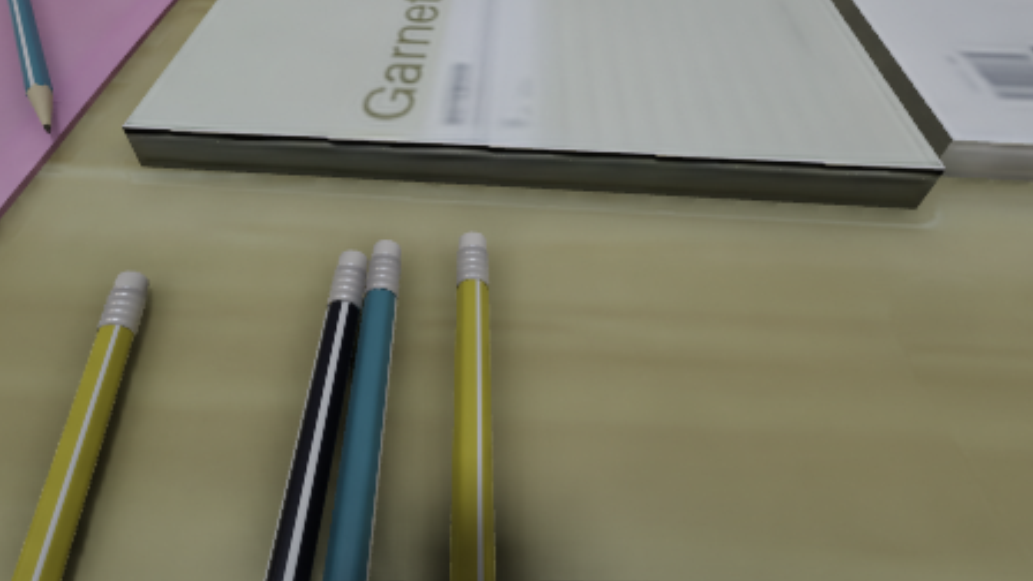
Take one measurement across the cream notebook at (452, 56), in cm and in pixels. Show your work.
Real size ≈ 20.8 cm
Edges: (184, 42), (885, 80)
Size in pixels = sqrt((885 - 184)^2 + (80 - 42)^2) = 702 px
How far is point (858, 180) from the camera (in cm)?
15.5
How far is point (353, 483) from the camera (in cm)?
10.4
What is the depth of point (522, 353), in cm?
13.0
